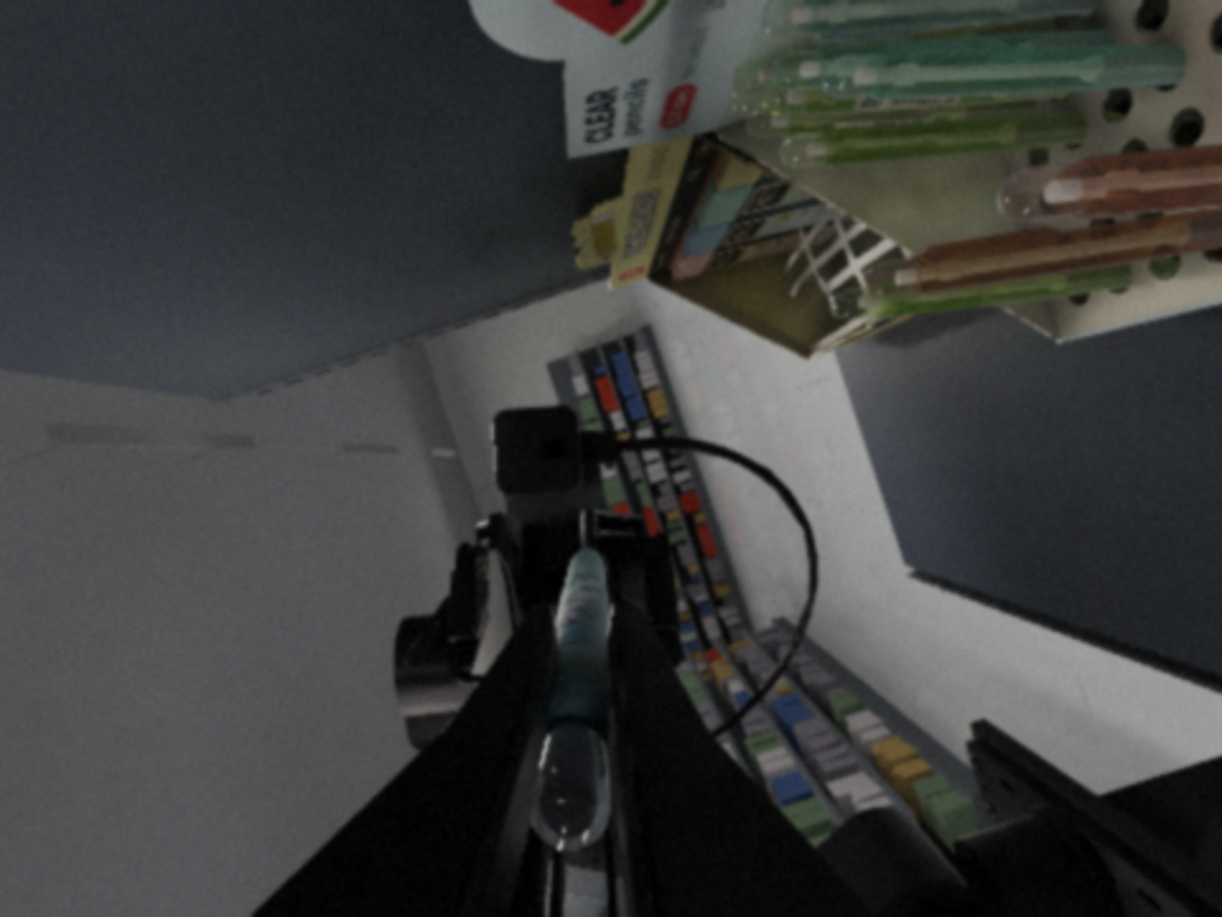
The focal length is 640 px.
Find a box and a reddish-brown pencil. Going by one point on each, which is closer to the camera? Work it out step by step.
Box: pixel (752, 250), depth ≈ 45.4 cm
Reddish-brown pencil: pixel (1118, 189), depth ≈ 11.6 cm
Comparison: 11.6 < 45.4
Closer to the camera: reddish-brown pencil
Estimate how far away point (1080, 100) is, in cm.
21.6
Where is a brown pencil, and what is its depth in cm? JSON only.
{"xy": [935, 266], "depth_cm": 17.1}
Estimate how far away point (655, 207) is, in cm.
34.9
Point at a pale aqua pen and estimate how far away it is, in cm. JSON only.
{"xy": [571, 785], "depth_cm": 6.3}
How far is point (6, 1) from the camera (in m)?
0.142
